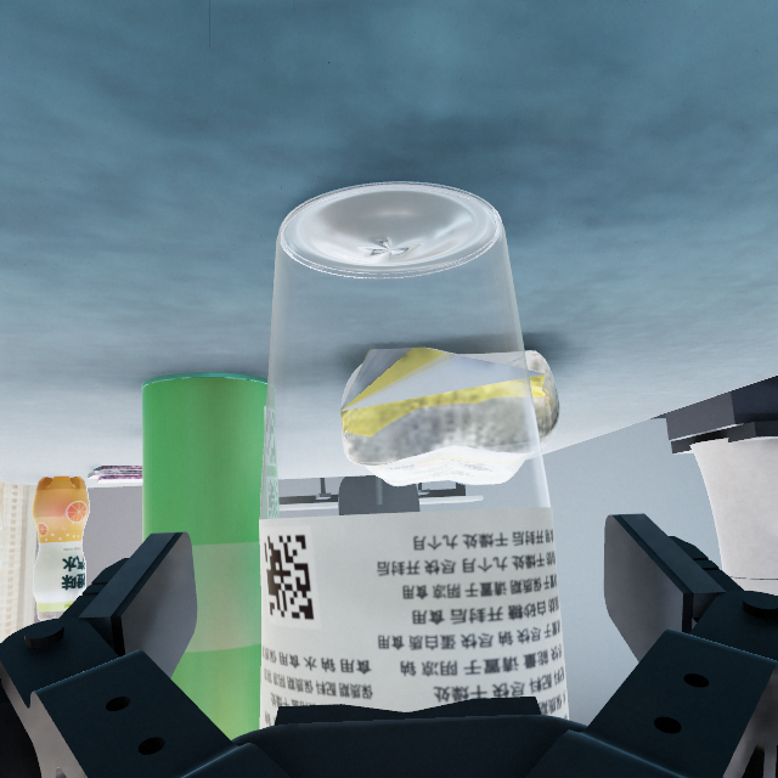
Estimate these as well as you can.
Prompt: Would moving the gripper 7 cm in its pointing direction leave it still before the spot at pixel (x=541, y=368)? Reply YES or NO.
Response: YES

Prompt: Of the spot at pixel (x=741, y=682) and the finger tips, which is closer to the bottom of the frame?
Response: The spot at pixel (x=741, y=682) is nearer the bottom of the frame than the finger tips.

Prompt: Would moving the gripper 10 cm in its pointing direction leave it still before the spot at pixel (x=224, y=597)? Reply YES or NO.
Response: YES

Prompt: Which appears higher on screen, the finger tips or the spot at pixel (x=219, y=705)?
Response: In the 2D image, the finger tips appear higher than the spot at pixel (x=219, y=705).

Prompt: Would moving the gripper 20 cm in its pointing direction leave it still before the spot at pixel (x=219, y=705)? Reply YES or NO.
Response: NO

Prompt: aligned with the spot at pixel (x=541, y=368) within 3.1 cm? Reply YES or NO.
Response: NO

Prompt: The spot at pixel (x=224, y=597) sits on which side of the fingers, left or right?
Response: From what I can see, left.

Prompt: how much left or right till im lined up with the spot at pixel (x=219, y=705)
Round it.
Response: Something like 7 cm to the left.

